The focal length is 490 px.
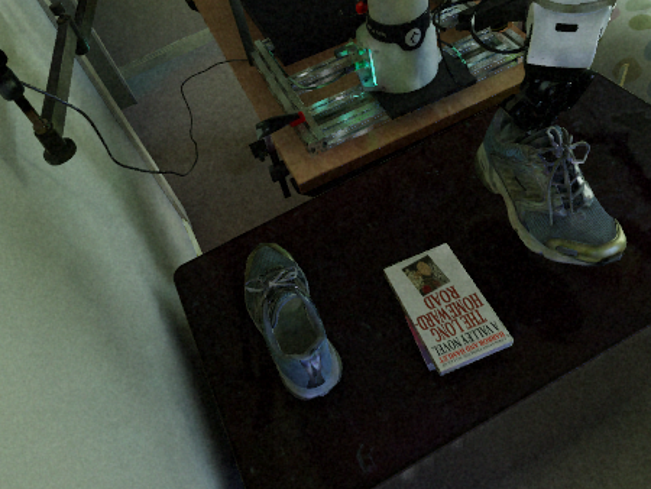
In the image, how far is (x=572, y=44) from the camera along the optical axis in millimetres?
508

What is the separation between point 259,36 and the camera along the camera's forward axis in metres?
1.29

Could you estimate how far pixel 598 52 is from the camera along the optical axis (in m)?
1.66

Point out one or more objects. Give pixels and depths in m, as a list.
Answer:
- blue grey trainer (271, 291): 0.710 m
- white paperback book (454, 343): 0.660 m

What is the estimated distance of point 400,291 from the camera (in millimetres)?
720

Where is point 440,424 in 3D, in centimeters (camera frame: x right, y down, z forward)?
(15.1, 23.6, 64.7)

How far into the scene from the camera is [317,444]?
66.0cm

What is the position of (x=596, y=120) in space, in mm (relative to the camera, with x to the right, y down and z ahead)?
(492, -224, 905)

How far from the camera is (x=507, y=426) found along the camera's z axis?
2.419 ft

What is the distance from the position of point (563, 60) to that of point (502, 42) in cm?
59.3

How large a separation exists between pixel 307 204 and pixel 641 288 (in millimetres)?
542

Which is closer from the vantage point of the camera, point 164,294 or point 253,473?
point 253,473

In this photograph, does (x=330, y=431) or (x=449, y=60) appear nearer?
(x=330, y=431)

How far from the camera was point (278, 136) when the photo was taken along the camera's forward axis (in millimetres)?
1060

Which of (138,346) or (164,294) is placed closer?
(138,346)

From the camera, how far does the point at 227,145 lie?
2232 millimetres

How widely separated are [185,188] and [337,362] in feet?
5.25

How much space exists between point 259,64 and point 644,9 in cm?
133.5
